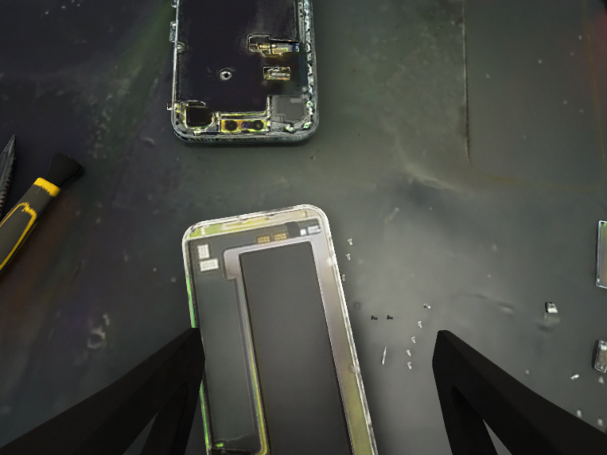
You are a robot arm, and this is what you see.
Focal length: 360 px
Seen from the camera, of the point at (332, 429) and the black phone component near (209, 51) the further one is the black phone component near (209, 51).
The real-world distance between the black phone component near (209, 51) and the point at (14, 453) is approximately 19.8 cm.
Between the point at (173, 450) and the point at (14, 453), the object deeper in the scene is the point at (173, 450).
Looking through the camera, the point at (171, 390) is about 8.7 cm away.
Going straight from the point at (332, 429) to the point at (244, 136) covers 15.0 cm.
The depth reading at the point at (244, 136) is 18.9 cm.
